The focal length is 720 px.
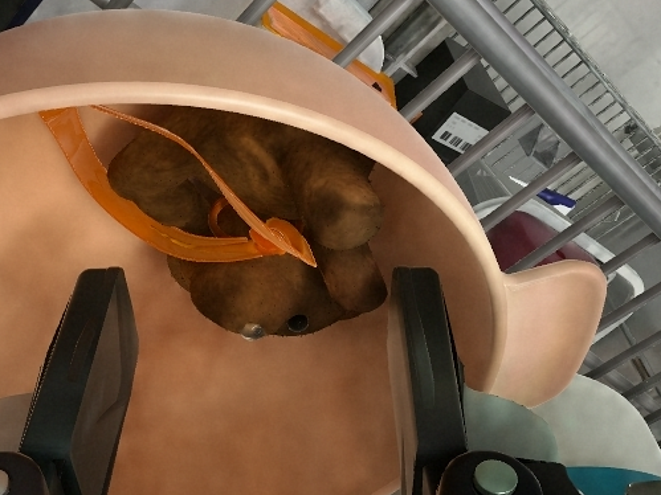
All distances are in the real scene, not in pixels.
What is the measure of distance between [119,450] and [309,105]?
0.12 meters

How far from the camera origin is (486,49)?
14.0cm

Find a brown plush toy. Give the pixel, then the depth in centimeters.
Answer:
[266, 236], 10.8 centimeters

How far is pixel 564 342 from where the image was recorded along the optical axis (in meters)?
0.13

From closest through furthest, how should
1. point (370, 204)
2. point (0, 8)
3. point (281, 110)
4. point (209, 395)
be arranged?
1. point (281, 110)
2. point (370, 204)
3. point (209, 395)
4. point (0, 8)

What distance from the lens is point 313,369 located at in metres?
0.17

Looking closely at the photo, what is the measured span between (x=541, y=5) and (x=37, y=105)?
2.576 feet

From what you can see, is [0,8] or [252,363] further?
[0,8]

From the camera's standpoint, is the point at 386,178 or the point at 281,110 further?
the point at 386,178

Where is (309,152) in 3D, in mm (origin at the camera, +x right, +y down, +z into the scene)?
(-3, -15, 112)

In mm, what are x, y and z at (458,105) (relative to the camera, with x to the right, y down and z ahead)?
(126, -140, 708)

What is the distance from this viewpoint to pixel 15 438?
0.10m

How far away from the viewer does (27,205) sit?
0.15 m

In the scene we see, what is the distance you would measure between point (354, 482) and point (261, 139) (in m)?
0.08

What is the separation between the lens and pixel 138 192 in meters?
0.13

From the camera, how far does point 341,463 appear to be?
0.16m

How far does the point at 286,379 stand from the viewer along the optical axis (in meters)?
0.18

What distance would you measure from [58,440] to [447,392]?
53 mm
